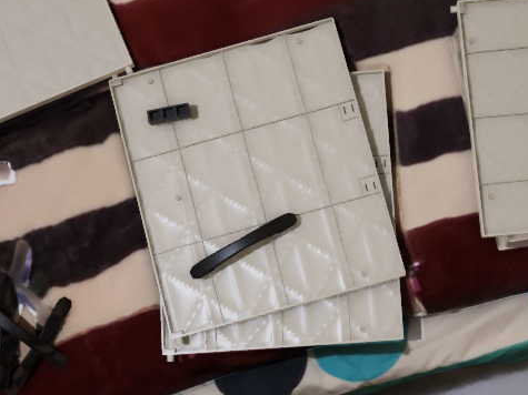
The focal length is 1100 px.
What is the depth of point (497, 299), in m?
1.133
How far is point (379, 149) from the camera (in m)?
1.127
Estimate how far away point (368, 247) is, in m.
1.100
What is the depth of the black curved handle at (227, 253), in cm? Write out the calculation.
True size ≈ 11.9 cm
Edges: (191, 274), (294, 216)
Size in the image = √((294 - 191)² + (274 - 216)²) = 118 px
Depth = focal length × true size / size in the image = 1100 × 11.9 / 118 = 110.9 cm
